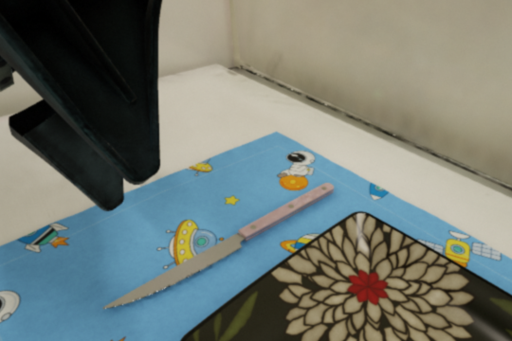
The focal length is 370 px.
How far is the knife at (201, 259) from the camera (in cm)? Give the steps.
True span ≈ 21.8 cm
Opposite edges: (124, 304), (333, 185)
Span in pixels = √((333 − 124)² + (304 − 185)²) = 241 px
Depth = focal length × true span / span in pixels = 370 × 21.8 / 241 = 33.5 cm
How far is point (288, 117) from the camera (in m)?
0.53
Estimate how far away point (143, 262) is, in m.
0.30
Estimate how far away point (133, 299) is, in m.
0.27
